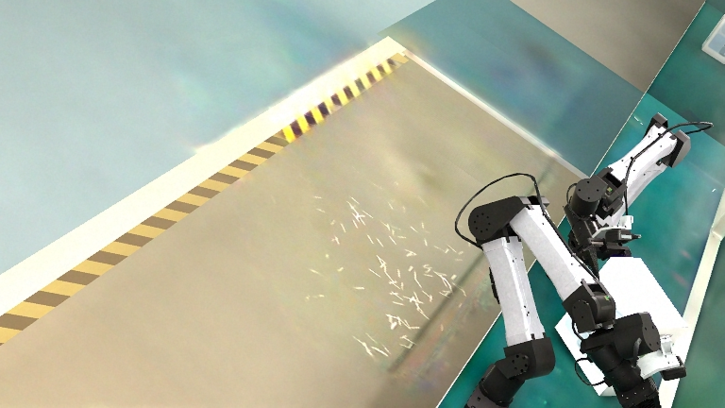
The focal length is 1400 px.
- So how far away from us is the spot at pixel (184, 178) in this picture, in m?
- 4.17 m
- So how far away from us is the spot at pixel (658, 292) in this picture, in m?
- 2.82 m
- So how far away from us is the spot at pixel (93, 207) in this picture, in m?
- 3.79 m
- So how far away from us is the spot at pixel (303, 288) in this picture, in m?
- 4.02 m
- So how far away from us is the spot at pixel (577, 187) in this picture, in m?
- 2.88 m
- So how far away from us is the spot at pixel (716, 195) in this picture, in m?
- 4.30 m
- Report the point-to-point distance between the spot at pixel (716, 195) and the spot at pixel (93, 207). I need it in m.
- 1.89 m
